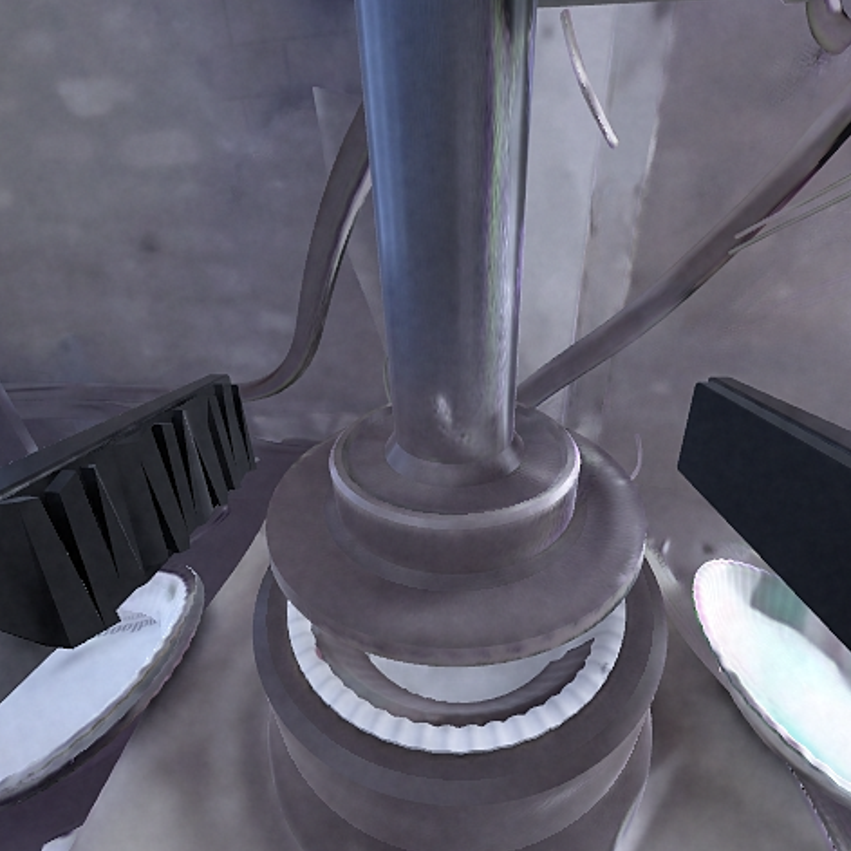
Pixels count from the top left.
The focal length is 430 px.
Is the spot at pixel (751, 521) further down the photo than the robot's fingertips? Yes
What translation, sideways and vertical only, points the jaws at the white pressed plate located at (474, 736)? 0.5 centimeters to the right / 12.6 centimeters down
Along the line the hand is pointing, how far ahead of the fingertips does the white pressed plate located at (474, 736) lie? Approx. 1.8 centimeters
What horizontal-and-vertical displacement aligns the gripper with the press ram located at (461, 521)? 0.1 centimeters to the left / 4.9 centimeters down
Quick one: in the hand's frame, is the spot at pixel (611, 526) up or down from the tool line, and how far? 6.8 centimeters down
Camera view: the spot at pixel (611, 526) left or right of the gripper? Right
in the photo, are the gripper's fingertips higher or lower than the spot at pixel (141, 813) Higher
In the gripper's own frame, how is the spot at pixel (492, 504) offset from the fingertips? 1.0 centimeters to the right / 5.0 centimeters down / 4.8 centimeters forward
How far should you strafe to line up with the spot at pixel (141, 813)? 15.4 centimeters to the left
